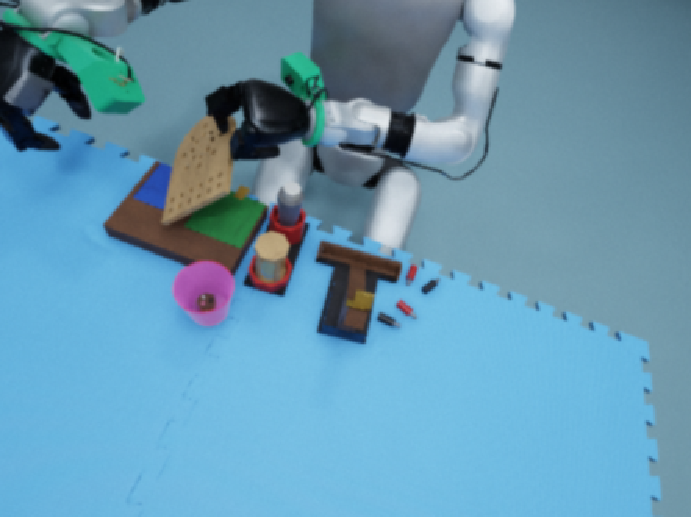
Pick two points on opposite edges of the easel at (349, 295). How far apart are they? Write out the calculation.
Physical size ≈ 14.7 cm
Opposite edges: (338, 337), (362, 251)
Size in pixels = √((362 - 338)² + (337 - 251)²) = 89 px
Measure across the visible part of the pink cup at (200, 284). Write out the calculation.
Physical size ≈ 8.1 cm
Opposite edges: (184, 268), (228, 312)
Size in pixels = √((228 - 184)² + (312 - 268)²) = 62 px
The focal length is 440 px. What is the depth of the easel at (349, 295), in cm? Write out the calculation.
Distance = focal length · physical size / size in pixels = 440 · 14.7 / 89 = 72.7 cm
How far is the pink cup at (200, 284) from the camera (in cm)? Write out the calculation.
Distance = focal length · physical size / size in pixels = 440 · 8.1 / 62 = 57.5 cm
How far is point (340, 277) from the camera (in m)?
0.712
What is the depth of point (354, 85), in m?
0.696
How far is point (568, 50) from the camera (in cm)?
195.8
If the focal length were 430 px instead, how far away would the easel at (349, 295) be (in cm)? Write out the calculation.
Distance = focal length · physical size / size in pixels = 430 · 14.7 / 89 = 71.0 cm
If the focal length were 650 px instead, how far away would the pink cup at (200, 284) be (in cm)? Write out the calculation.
Distance = focal length · physical size / size in pixels = 650 · 8.1 / 62 = 84.9 cm
